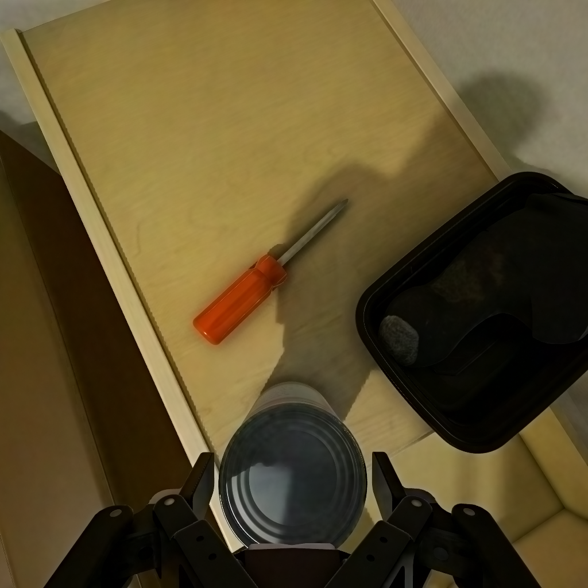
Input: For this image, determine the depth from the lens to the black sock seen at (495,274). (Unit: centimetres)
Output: 22.7
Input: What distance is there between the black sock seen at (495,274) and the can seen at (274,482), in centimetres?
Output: 20.5
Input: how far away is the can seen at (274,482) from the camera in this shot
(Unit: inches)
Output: 6.3
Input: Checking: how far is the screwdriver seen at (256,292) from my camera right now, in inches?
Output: 10.1
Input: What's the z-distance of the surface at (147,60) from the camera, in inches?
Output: 12.9
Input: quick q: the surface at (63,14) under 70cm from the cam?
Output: Yes.
